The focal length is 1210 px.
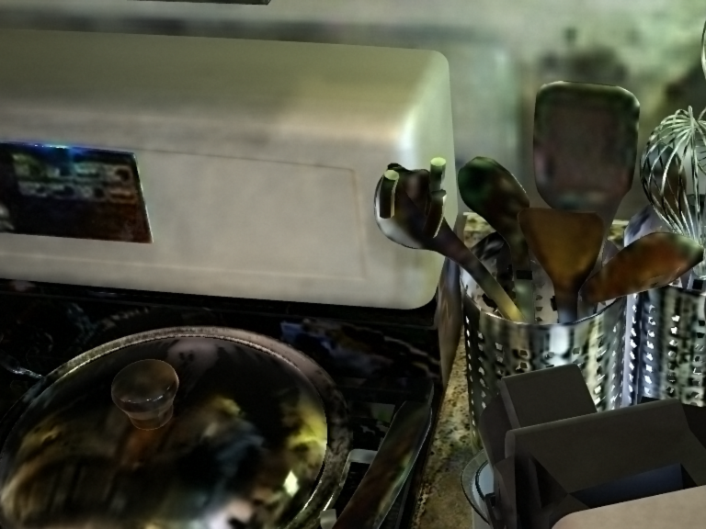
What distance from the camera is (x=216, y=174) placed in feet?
2.997

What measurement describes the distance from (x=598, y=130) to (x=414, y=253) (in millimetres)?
170

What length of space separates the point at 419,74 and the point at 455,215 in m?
0.164

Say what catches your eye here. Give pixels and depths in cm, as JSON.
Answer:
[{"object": "pan", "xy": [416, 426], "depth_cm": 83.1}, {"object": "dark serving spoon", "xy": [484, 174], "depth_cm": 84.4}, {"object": "dark pasta fork", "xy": [414, 196], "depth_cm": 81.2}, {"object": "small whisk", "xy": [700, 274], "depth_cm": 87.5}, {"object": "wooden spatula", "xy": [563, 244], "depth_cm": 84.6}]

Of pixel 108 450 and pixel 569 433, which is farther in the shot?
pixel 108 450

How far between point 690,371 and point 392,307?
23.2cm

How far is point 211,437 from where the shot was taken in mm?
845

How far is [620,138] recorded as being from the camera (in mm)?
828

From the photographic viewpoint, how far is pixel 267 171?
0.900 meters

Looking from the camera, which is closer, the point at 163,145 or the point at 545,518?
the point at 545,518

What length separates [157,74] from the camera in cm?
92.9

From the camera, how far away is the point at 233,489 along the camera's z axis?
2.682 ft

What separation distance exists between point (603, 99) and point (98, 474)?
1.406ft

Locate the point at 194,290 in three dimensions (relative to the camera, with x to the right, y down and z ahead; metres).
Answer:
(-0.128, 0.021, 0.984)

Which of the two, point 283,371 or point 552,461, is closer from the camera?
point 552,461

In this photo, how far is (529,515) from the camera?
1.477 feet

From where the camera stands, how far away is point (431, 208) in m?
0.798

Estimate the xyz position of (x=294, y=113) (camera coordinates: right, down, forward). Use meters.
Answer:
(-0.042, -0.109, 0.877)
